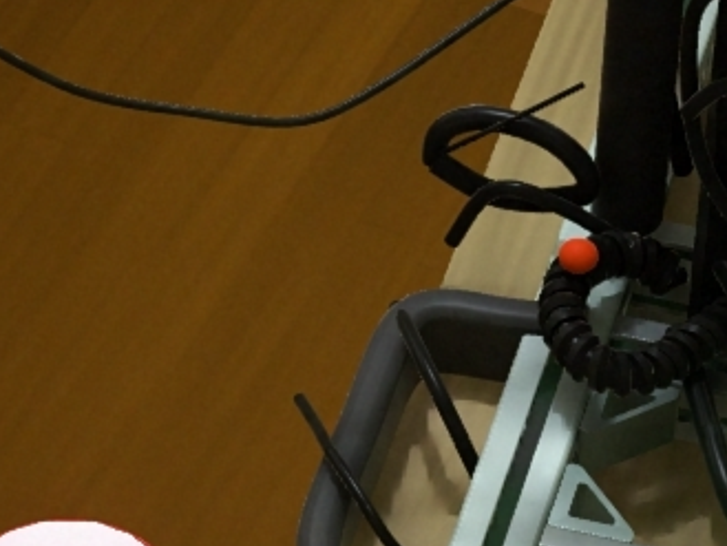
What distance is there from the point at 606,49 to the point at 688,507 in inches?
8.20

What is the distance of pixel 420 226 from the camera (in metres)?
3.49

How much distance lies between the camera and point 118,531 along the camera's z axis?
897 mm

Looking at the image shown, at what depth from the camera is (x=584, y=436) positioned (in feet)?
6.96

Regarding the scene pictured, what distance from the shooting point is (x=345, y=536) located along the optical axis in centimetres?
208.5

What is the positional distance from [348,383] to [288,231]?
159mm

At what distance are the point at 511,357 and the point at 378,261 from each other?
129.4 centimetres

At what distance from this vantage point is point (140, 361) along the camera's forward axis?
133.19 inches

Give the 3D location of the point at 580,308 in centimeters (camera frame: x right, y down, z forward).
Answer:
(9.6, 1.6, 211.3)

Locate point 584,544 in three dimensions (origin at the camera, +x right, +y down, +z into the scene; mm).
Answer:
(96, 118, 2069)

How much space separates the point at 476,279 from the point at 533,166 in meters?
0.08

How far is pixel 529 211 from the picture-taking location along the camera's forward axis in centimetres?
218.6

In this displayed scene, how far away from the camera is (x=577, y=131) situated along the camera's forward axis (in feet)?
7.55

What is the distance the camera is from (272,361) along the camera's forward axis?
11.112 ft

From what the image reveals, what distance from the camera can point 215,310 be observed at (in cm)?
342.1

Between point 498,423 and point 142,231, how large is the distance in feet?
4.52

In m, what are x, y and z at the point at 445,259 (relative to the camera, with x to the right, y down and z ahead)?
(0.059, -0.010, 3.464)
